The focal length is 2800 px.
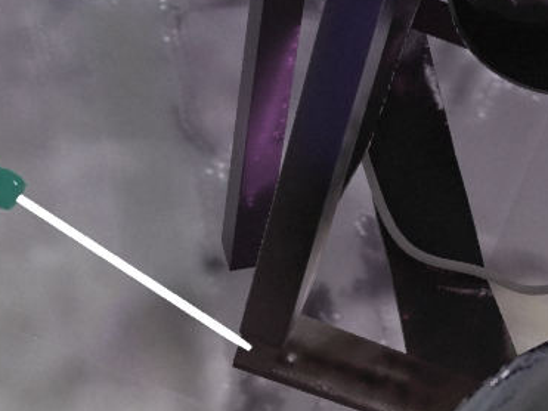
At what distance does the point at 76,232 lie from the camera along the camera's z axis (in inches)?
54.14

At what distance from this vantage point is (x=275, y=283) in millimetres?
1382

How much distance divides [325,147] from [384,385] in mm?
185

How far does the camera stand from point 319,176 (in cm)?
130.4

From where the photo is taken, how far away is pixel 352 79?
4.076ft

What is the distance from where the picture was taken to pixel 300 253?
4.446 ft

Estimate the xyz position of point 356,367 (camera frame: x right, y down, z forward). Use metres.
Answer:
(0.042, 0.082, 1.429)

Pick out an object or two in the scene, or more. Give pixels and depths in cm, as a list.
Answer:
- green handled screwdriver [5, 184]: 137.4 cm

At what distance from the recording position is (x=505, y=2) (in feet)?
4.84

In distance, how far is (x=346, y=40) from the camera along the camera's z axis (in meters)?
1.22

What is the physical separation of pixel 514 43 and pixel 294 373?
21.7cm

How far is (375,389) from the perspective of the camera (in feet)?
4.67

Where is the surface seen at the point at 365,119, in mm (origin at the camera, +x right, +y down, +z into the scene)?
(49, -46, 1506)
